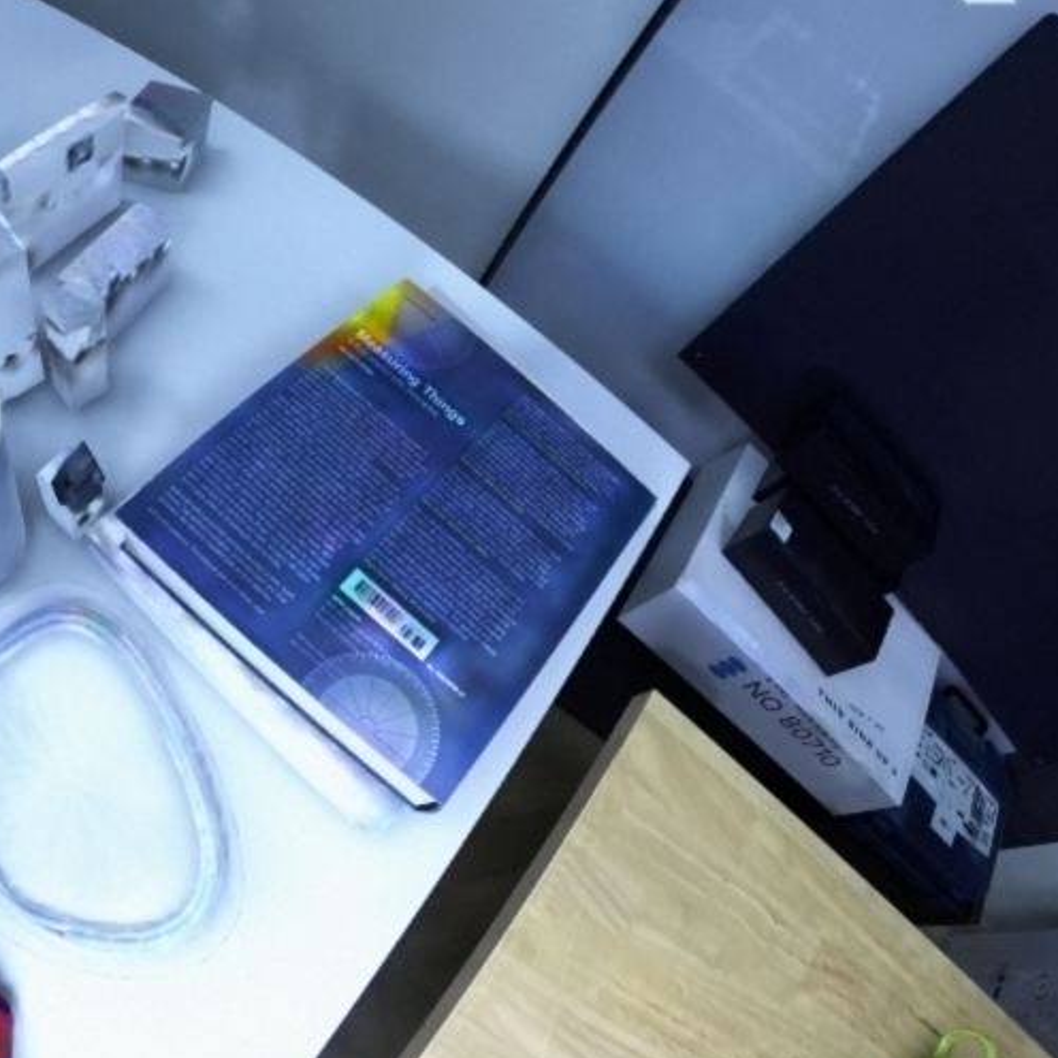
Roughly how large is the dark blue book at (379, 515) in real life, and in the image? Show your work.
Actual size ≈ 21.1 cm
Edges: (247, 398), (545, 663)
Apparent size = sqrt((545 - 247)^2 + (663 - 398)^2) = 399 px
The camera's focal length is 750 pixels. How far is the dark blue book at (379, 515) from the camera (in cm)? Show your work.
Distance from the camera = focal length * actual size / apparent size = 750 * 21.1 / 399 = 39.7 cm
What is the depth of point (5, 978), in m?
0.308
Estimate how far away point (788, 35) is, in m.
0.538
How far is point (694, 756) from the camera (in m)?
0.545
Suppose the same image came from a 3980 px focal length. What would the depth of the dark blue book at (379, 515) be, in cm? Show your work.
Distance from the camera = focal length * actual size / apparent size = 3980 * 21.1 / 399 = 210.5 cm
